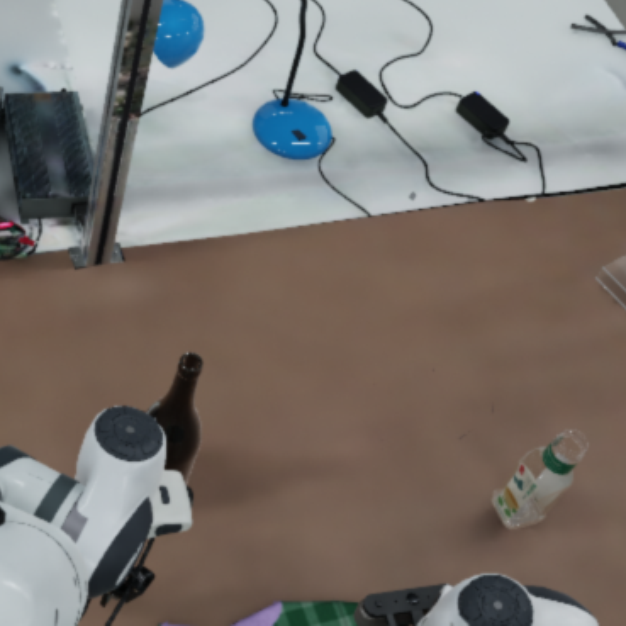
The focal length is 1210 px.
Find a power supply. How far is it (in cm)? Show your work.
Position in the image: (36, 117)
Endpoints: (12, 165), (91, 152)
Apparent size = √((91 - 12)² + (165 - 152)²) = 80 px
Actual size ≈ 13.1 cm
Distance from the camera = focal length · actual size / apparent size = 1210 · 13.1 / 80 = 198.1 cm
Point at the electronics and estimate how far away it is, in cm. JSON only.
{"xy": [4, 226], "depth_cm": 187.6}
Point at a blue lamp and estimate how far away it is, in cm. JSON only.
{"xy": [311, 136], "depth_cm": 211.5}
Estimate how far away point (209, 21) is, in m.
2.316
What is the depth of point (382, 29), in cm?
237.7
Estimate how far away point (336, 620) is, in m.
1.560
